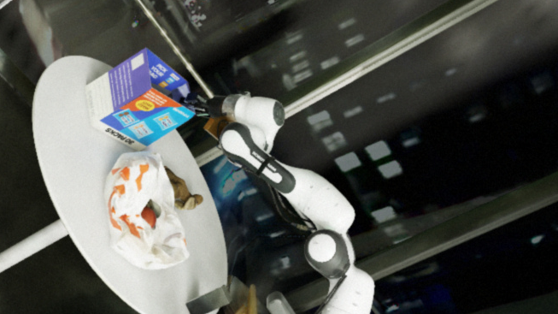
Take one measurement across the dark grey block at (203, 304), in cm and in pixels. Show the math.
True size ≈ 13.0 cm
Edge pixels: (188, 311), (228, 293)
Size in the image = √((228 − 188)² + (311 − 293)²) = 44 px
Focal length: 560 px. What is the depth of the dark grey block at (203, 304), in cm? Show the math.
Distance = focal length × true size ÷ size in the image = 560 × 13.0 ÷ 44 = 165.5 cm
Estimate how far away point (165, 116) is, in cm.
168.6
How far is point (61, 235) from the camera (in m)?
1.83
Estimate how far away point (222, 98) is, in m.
1.67
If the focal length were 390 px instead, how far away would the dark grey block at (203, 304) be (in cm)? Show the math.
Distance = focal length × true size ÷ size in the image = 390 × 13.0 ÷ 44 = 115.2 cm
